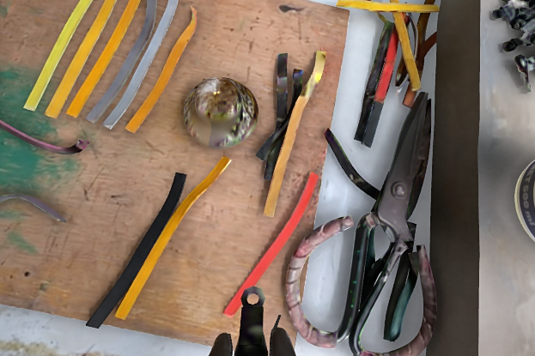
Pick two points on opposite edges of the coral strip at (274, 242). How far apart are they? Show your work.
Actual span ≈ 13.3 cm
Opposite edges: (229, 317), (317, 175)
Apparent span = √((317 − 229)² + (317 − 175)²) = 167 px
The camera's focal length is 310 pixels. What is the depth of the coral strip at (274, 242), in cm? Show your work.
Depth = focal length × actual span / apparent span = 310 × 13.3 / 167 = 24.7 cm
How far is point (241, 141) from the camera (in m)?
0.262
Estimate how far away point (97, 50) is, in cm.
27.2
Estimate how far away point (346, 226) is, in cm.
24.9
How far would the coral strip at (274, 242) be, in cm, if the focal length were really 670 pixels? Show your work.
Depth = focal length × actual span / apparent span = 670 × 13.3 / 167 = 53.4 cm
